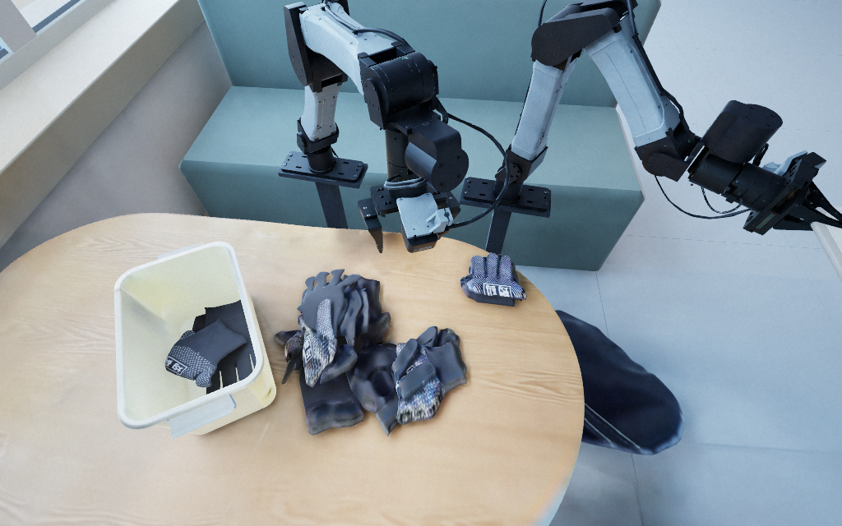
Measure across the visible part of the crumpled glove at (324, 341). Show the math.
Actual size ≈ 5.7 cm
Edges: (303, 345), (336, 340)
Apparent size = √((336 - 303)² + (345 - 340)²) = 33 px
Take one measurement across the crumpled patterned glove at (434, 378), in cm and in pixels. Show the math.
Actual size ≈ 12.2 cm
Edges: (395, 382), (466, 375)
Apparent size = √((466 - 395)² + (382 - 375)²) = 71 px
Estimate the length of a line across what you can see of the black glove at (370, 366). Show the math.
Actual size ≈ 11.7 cm
Edges: (369, 410), (372, 342)
Apparent size = √((372 - 369)² + (410 - 342)²) = 68 px
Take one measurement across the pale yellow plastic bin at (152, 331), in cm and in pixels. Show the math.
Actual size ≈ 29.0 cm
Edges: (157, 259), (205, 433)
Apparent size = √((205 - 157)² + (433 - 259)²) = 180 px
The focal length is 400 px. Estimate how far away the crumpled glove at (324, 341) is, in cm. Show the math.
Depth = focal length · actual size / apparent size = 400 · 5.7 / 33 = 69.1 cm
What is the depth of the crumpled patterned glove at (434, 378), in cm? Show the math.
Depth = focal length · actual size / apparent size = 400 · 12.2 / 71 = 68.7 cm
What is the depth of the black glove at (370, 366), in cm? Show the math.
Depth = focal length · actual size / apparent size = 400 · 11.7 / 68 = 68.8 cm
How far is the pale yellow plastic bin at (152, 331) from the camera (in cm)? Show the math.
Depth = focal length · actual size / apparent size = 400 · 29.0 / 180 = 64.4 cm
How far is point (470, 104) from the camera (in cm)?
147.1
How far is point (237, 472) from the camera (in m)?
0.62
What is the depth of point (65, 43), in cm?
119.5
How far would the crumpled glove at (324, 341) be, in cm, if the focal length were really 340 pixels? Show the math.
Depth = focal length · actual size / apparent size = 340 · 5.7 / 33 = 58.7 cm
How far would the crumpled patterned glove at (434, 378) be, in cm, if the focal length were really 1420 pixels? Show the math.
Depth = focal length · actual size / apparent size = 1420 · 12.2 / 71 = 244.0 cm
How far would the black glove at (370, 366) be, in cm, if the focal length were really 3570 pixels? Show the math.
Depth = focal length · actual size / apparent size = 3570 · 11.7 / 68 = 614.2 cm
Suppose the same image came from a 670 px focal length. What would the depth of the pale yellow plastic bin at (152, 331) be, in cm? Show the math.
Depth = focal length · actual size / apparent size = 670 · 29.0 / 180 = 107.9 cm
